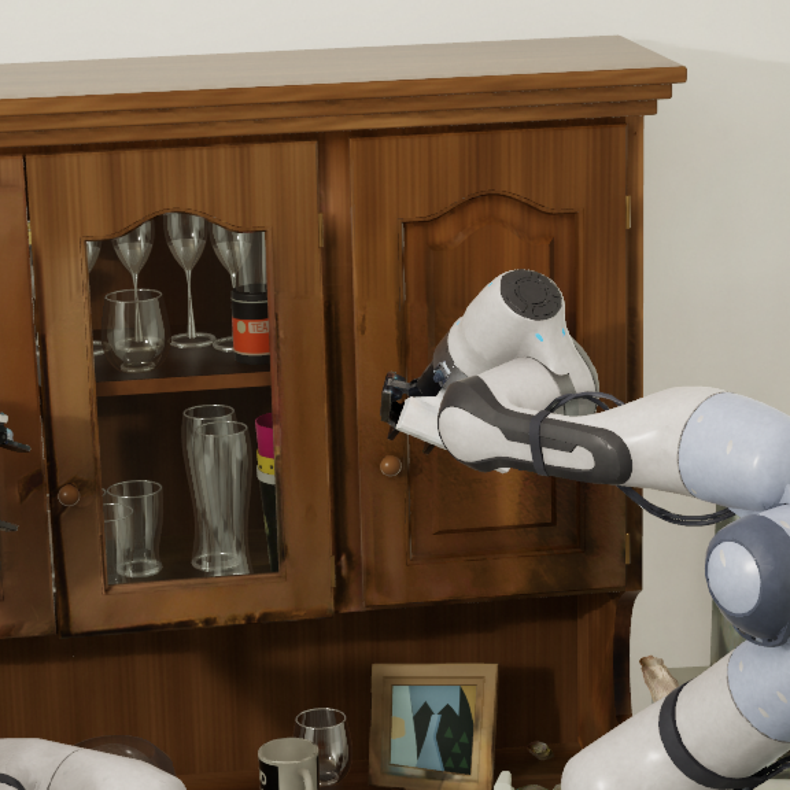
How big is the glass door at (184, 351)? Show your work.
Physical span ≈ 59.1 cm
Opposite edges: (171, 146), (203, 627)
Span in the image = √((203 − 171)² + (627 − 146)²) = 482 px
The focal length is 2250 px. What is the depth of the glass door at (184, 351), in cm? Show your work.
Depth = focal length × physical span ÷ span in the image = 2250 × 59.1 ÷ 482 = 275.9 cm
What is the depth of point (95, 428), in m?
2.678
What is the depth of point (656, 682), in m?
2.937
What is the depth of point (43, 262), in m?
2.617
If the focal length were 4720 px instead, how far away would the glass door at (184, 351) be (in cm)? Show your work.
Depth = focal length × physical span ÷ span in the image = 4720 × 59.1 ÷ 482 = 578.7 cm
